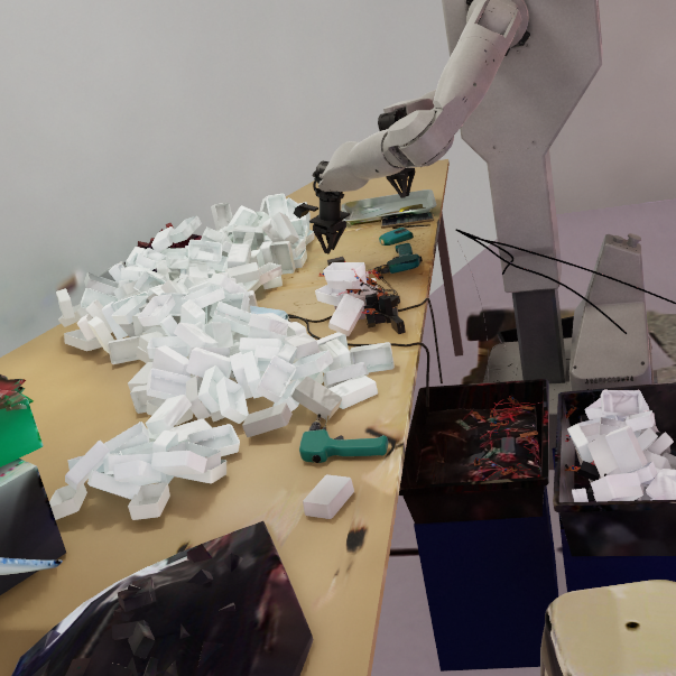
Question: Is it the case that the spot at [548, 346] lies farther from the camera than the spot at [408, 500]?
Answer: Yes

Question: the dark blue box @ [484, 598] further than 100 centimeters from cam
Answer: Yes

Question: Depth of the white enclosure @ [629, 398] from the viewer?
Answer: Roughly 238 centimeters

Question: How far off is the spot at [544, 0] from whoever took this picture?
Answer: Roughly 258 centimeters

